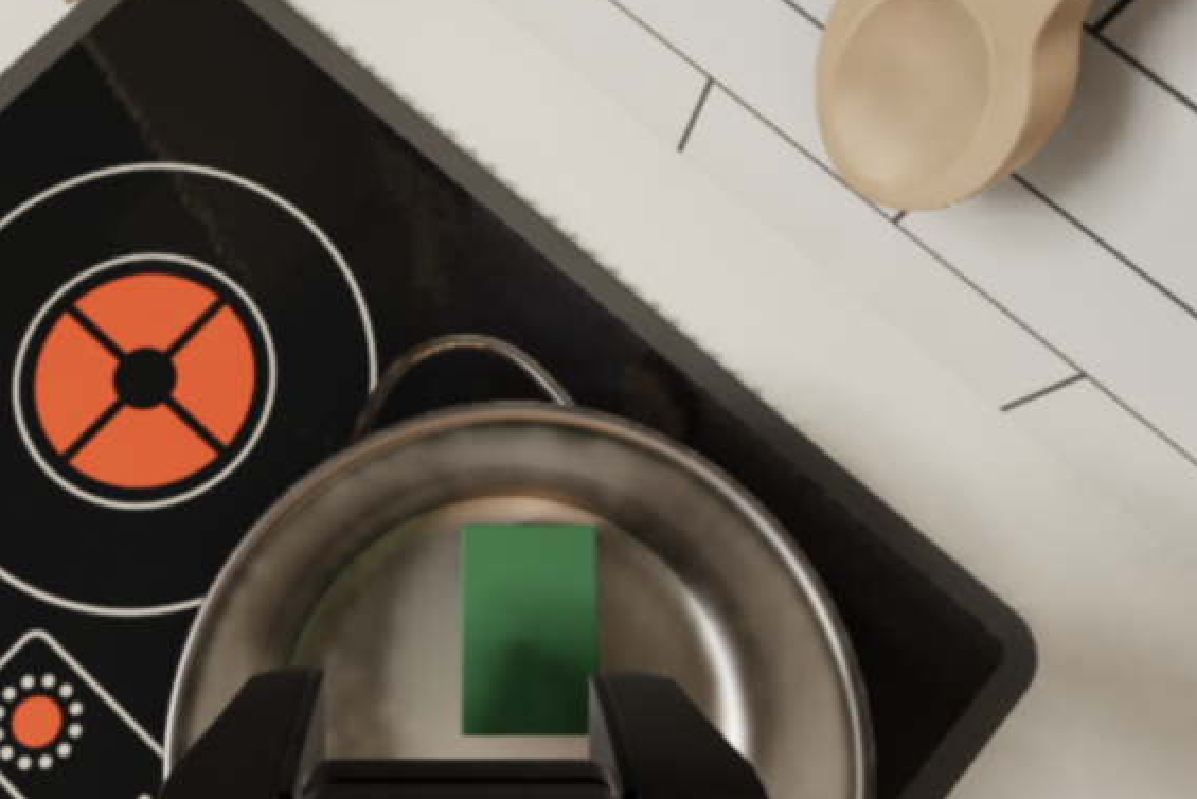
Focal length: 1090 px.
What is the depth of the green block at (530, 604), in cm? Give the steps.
Actual span ≈ 3.8 cm
Edge pixels: (530, 525), (530, 735)
Apparent span = 735 - 525 = 210 px
Depth = focal length × actual span / apparent span = 1090 × 3.8 / 210 = 19.7 cm
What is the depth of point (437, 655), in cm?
23.9
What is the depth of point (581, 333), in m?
0.26
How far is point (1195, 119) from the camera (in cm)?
15.6
